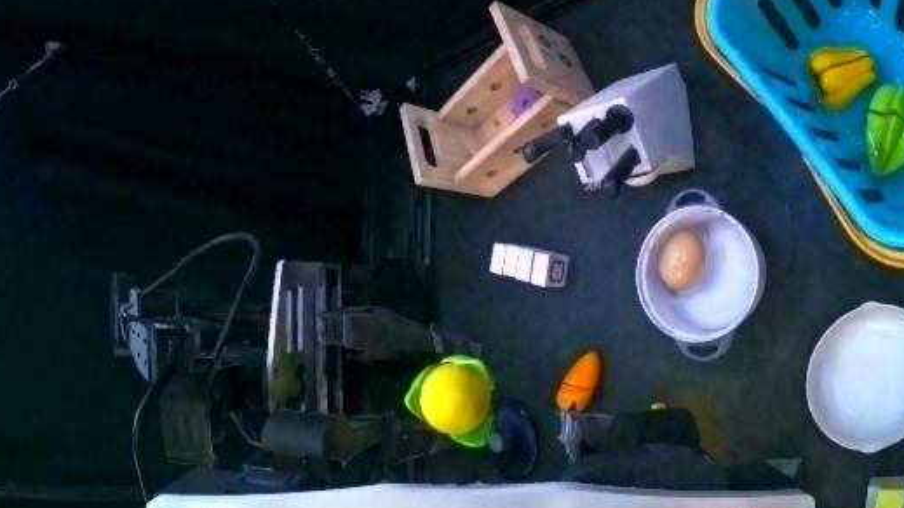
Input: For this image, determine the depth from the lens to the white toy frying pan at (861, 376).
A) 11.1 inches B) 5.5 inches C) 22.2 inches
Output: A
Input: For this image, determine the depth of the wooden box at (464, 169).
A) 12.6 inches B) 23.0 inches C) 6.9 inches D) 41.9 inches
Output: B
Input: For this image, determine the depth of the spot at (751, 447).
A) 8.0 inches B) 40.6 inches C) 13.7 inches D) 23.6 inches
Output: C
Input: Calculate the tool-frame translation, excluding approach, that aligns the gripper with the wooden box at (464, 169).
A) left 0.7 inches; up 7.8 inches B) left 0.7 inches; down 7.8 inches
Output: A
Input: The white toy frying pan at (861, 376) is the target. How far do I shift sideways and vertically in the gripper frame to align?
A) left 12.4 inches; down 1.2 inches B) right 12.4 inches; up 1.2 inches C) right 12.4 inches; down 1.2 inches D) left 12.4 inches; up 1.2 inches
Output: C
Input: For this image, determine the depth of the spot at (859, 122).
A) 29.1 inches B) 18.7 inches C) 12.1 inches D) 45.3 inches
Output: C
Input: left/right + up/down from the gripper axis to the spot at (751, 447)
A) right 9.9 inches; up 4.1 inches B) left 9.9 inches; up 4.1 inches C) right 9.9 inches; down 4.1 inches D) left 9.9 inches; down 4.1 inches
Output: C
